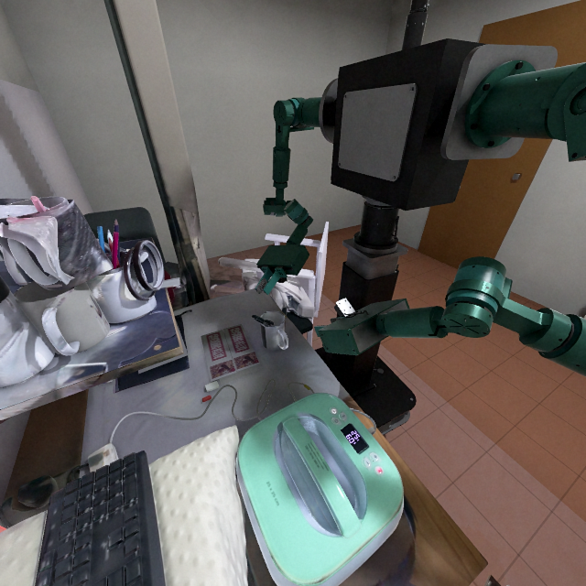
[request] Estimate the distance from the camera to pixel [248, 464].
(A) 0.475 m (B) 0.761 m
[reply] (A) 0.475 m
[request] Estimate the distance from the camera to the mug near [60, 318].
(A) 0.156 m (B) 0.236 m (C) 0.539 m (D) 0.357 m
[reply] (D) 0.357 m
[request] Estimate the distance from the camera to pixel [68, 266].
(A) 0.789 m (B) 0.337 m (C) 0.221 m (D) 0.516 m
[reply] (B) 0.337 m
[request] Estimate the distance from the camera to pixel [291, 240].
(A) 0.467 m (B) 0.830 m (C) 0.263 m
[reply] (B) 0.830 m
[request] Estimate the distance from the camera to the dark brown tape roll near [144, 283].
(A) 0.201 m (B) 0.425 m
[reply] (B) 0.425 m
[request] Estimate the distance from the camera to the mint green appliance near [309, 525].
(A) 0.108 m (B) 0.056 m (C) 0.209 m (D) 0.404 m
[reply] (D) 0.404 m
